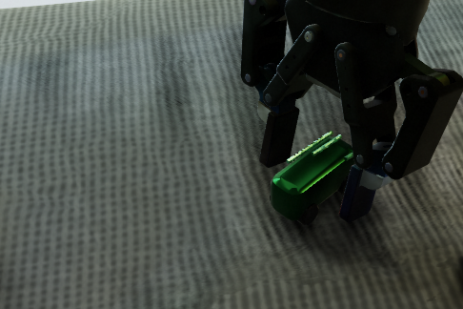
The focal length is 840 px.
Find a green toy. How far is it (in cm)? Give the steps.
Location: (302, 191)
Edge pixels: (293, 155), (329, 196)
Span in the image = sqrt((329 - 293)^2 + (196 - 155)^2) = 55 px
Physical span ≈ 3.3 cm
Depth = focal length * physical span / span in the image = 840 * 3.3 / 55 = 50.4 cm
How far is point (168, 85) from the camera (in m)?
0.58
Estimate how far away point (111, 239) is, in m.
0.49
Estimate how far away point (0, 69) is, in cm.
59.9
